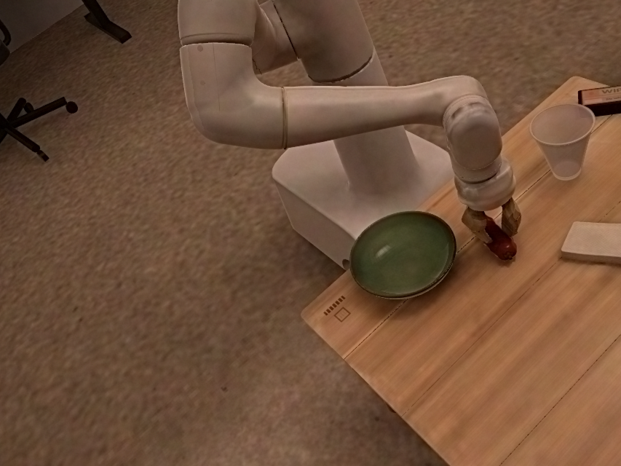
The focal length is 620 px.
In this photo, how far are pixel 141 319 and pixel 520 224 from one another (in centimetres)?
133.1

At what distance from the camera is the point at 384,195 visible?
1518 mm

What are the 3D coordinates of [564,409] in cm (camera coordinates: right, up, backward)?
(37.3, -25.9, -90.5)

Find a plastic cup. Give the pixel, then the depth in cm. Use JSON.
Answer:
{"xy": [563, 141], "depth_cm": 118.1}

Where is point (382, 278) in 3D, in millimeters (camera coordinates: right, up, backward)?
(136, -86, -1174)

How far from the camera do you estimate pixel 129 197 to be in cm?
254.0

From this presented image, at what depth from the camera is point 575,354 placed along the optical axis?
95.2 cm

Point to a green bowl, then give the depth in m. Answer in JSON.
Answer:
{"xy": [428, 253], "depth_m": 1.174}

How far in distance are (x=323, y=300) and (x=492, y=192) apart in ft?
1.299

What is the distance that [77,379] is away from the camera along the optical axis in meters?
1.976

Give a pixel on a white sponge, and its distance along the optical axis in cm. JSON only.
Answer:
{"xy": [587, 244], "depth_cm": 104.6}

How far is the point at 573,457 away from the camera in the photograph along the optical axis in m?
0.858

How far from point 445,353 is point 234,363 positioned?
0.883m

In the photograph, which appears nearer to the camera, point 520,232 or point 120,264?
point 520,232

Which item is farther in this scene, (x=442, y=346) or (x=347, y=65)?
(x=347, y=65)

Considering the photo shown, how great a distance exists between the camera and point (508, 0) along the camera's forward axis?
8.057 feet

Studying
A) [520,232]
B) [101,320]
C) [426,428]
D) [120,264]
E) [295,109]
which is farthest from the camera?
[120,264]

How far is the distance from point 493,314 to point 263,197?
4.230 ft

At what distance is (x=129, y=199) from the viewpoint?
99.51 inches

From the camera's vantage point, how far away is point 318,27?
1.215 metres
